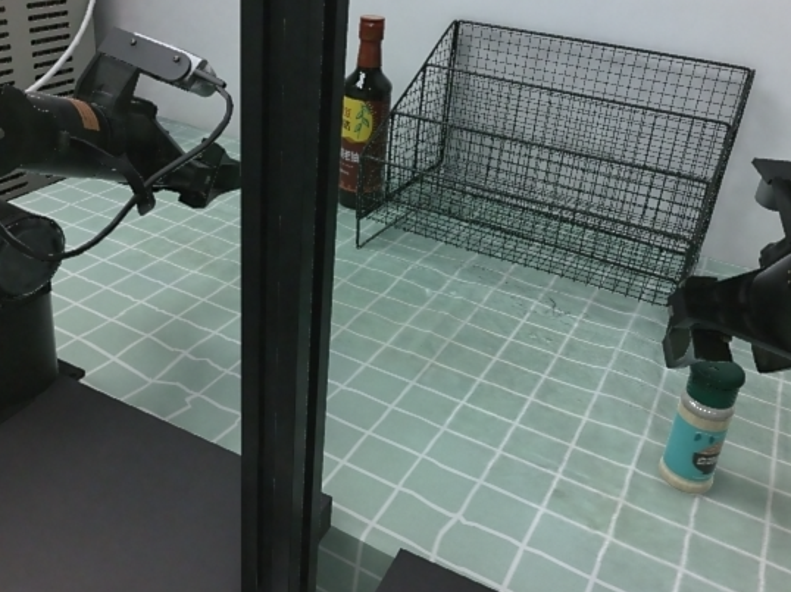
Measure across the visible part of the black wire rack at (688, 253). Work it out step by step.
True size ≈ 36.8 cm
Edge pixels: (379, 125), (718, 189)
Size in pixels = √((718 − 379)² + (189 − 125)²) = 345 px
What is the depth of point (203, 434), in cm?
58.3
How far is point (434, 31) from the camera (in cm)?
100.0
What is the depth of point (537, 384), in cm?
66.9
